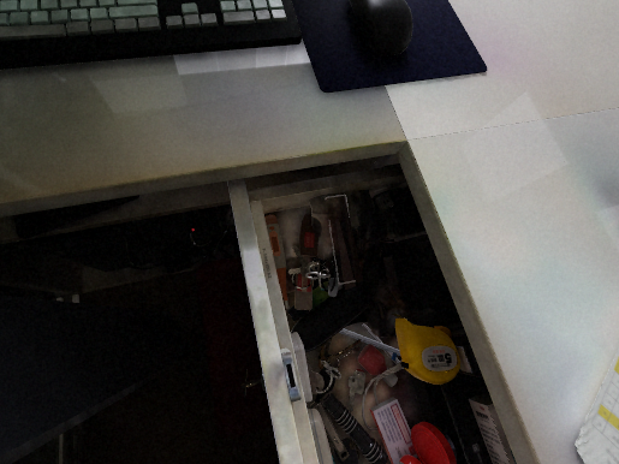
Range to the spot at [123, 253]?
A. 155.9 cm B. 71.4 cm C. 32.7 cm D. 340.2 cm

B.

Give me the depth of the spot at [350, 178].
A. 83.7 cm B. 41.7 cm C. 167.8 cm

B.

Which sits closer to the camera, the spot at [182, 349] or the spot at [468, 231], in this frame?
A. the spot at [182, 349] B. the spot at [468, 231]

B.

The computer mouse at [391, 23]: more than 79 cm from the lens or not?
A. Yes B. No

B.

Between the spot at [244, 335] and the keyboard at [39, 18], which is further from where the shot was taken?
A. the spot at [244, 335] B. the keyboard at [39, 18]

A.

